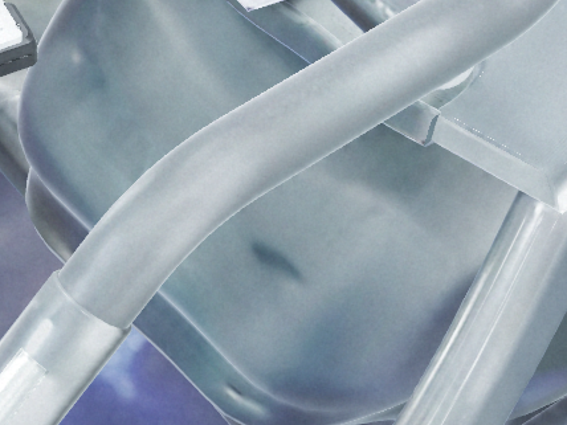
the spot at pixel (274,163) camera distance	3 feet
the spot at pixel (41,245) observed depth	8 feet
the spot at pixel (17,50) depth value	5 feet
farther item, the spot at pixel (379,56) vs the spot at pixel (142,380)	the spot at pixel (142,380)
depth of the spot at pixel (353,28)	5 feet
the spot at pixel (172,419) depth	8 feet
